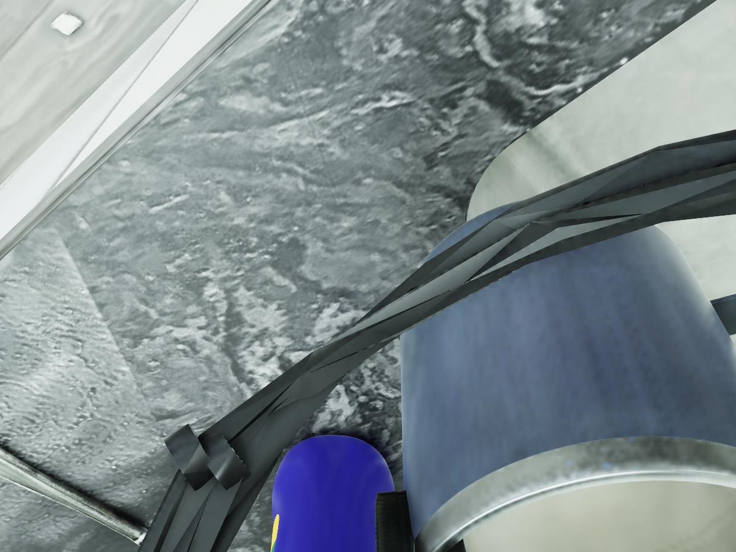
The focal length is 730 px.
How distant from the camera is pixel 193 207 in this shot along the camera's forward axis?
0.870ft

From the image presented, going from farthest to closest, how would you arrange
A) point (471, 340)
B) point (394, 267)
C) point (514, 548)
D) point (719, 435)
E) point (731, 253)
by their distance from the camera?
point (731, 253) > point (394, 267) > point (514, 548) > point (471, 340) > point (719, 435)

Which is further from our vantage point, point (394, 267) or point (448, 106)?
point (394, 267)

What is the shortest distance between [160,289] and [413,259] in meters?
0.100

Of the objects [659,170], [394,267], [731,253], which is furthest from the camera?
[731,253]

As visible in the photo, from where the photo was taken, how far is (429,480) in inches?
6.06

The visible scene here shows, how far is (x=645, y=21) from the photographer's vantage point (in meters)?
0.222

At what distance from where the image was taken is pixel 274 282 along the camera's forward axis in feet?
0.932

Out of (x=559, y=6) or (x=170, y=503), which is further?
(x=559, y=6)

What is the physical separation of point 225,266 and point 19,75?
1.045 metres

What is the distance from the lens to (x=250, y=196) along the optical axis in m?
0.262

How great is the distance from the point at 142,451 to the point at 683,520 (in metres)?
0.243

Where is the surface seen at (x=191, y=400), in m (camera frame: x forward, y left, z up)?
(0.324, 0.079, -0.056)

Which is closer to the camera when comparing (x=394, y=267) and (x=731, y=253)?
(x=394, y=267)

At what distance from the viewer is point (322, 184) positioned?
25.8cm

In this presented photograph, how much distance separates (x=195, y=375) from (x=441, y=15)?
0.597 feet

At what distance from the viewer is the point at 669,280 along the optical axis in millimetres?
177

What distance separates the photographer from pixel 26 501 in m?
0.370

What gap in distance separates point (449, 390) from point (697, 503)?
8.6 centimetres

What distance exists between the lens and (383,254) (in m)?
0.275

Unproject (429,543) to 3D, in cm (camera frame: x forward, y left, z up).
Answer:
(14.3, -1.2, -5.3)

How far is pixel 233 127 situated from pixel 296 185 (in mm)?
30

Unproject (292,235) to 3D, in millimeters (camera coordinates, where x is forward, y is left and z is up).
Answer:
(271, 28, 15)
